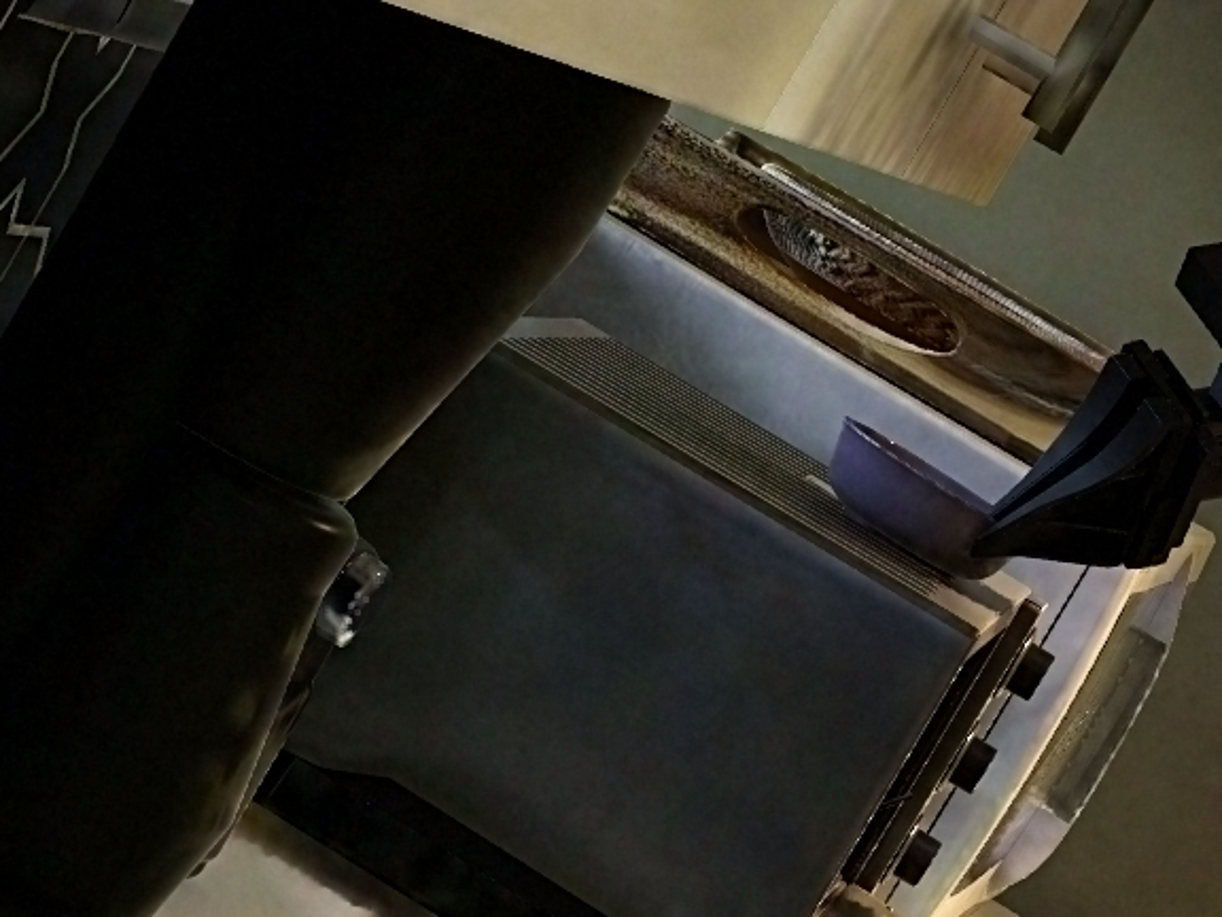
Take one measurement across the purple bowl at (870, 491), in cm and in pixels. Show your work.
Actual size ≈ 10.3 cm
Edge pixels: (831, 454), (1003, 564)
Size in pixels = √((1003 − 831)² + (564 − 454)²) = 204 px
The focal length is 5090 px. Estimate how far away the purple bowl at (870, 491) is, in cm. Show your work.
Distance from the camera = focal length × actual size / size in pixels = 5090 × 10.3 / 204 = 257.0 cm
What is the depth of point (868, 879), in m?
2.782
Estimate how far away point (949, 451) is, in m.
2.918
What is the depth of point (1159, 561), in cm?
256.8
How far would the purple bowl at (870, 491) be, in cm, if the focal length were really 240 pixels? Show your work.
Distance from the camera = focal length × actual size / size in pixels = 240 × 10.3 / 204 = 12.1 cm
